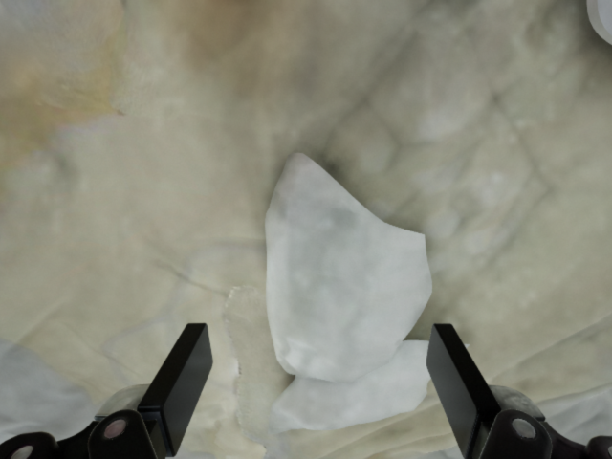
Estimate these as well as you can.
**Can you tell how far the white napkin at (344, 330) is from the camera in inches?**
5.8

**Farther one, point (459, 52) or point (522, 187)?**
point (522, 187)

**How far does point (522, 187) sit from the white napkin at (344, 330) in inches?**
4.6

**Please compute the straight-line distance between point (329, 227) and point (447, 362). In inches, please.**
2.6

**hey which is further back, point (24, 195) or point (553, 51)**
point (24, 195)

